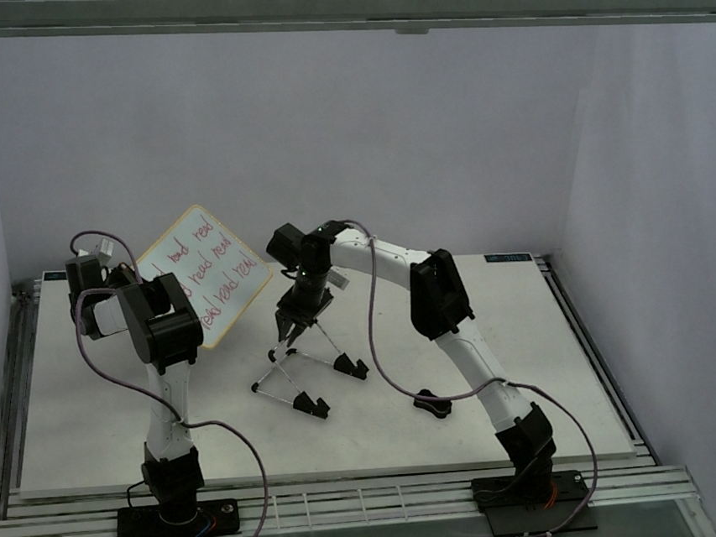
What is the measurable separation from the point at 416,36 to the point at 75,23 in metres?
1.322

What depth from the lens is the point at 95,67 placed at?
8.131ft

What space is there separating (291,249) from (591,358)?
708 mm

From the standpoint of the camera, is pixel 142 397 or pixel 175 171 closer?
pixel 142 397

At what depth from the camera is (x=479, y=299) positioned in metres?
2.667

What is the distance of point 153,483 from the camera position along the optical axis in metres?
1.972

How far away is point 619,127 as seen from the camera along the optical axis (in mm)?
2492

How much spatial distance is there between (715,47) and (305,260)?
0.784 meters

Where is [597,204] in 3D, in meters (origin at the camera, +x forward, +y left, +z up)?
(2.641, -0.514, 0.138)

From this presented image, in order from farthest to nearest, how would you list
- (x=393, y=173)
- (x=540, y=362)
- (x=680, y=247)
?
(x=393, y=173) > (x=540, y=362) > (x=680, y=247)

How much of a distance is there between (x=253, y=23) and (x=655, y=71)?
1.179m

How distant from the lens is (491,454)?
88.10 inches

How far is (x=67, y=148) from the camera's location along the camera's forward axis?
8.416 ft

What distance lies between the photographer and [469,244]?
2.842 m

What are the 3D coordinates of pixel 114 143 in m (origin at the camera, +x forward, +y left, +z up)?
(2.574, 0.510, 0.263)

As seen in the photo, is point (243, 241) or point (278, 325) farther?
point (243, 241)

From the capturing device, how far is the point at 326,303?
230.8 centimetres
